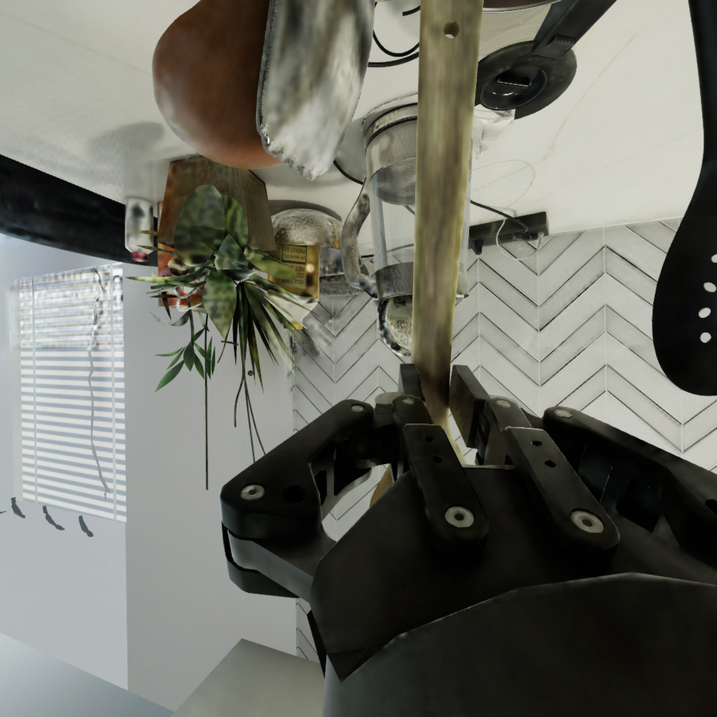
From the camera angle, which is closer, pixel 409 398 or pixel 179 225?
pixel 409 398

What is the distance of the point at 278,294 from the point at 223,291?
0.374ft

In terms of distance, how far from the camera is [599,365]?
0.911 meters

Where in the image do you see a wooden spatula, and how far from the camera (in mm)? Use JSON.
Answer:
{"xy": [455, 74], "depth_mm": 152}

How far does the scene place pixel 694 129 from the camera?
0.522 m

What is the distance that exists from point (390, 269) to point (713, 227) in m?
0.329

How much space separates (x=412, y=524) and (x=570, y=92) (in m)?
0.573

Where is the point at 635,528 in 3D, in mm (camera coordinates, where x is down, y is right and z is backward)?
(38, 62, -81)

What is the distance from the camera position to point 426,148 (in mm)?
156

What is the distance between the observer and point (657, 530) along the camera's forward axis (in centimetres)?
9.4

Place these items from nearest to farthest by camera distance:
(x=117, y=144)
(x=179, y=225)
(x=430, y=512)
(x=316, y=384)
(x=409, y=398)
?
(x=430, y=512) → (x=409, y=398) → (x=179, y=225) → (x=117, y=144) → (x=316, y=384)

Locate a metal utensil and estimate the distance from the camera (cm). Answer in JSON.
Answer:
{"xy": [314, 57], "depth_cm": 13.3}

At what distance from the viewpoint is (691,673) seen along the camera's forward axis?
1.23 inches

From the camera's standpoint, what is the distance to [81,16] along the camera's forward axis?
1.107 feet

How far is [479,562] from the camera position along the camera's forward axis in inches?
2.76

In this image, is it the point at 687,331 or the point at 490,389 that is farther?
the point at 490,389

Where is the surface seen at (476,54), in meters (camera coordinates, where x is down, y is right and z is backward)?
(-0.127, 0.049, -0.151)

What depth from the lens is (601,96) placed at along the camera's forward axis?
1.486 feet

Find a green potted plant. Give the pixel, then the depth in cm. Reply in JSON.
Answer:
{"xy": [232, 199], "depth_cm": 51.9}

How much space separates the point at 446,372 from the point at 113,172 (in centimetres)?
71.9
